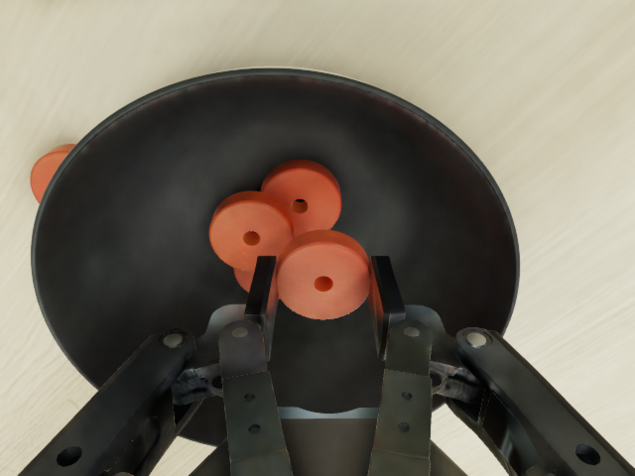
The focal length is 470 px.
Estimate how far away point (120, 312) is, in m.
0.207
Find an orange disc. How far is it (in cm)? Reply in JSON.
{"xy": [319, 214], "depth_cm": 20.8}
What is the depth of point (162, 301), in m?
0.226
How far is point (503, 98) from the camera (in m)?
0.196
